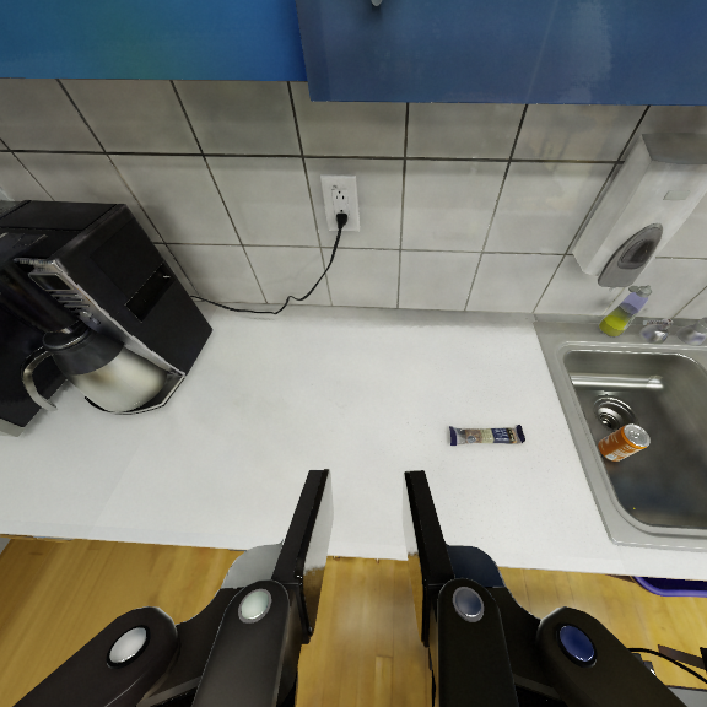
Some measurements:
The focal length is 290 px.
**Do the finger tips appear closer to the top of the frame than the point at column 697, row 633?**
Yes.

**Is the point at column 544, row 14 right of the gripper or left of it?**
The point at column 544, row 14 lies to the gripper's right.

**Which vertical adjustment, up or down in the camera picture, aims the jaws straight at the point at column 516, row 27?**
To face the point at column 516, row 27 head-on, the arm should shift in its camera frame up.

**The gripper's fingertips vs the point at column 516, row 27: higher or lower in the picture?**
In the picture, the gripper's fingertips appear lower than the point at column 516, row 27.

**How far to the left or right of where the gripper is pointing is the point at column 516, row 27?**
In the left-right direction, the point at column 516, row 27 is displaced from the claw by 9.0 cm to the right.

